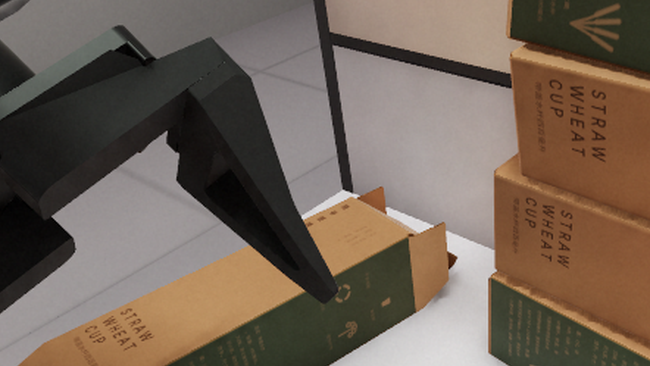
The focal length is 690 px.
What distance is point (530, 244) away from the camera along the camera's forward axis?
34.1 centimetres

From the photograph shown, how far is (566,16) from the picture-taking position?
0.900 feet

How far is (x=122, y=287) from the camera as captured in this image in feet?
5.909

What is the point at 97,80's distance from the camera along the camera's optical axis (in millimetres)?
212

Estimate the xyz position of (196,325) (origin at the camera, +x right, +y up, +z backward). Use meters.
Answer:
(-0.068, -0.077, -0.375)

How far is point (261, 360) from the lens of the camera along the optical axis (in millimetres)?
387

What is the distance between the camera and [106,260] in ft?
6.301

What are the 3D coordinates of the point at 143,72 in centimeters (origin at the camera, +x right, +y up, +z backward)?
(-5.2, 3.1, -21.8)

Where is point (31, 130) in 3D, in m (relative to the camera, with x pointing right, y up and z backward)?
(-0.077, 0.013, -0.199)

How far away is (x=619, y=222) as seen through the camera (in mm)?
291

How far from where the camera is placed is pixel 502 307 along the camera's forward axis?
376 mm

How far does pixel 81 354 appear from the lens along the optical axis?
36.9 cm
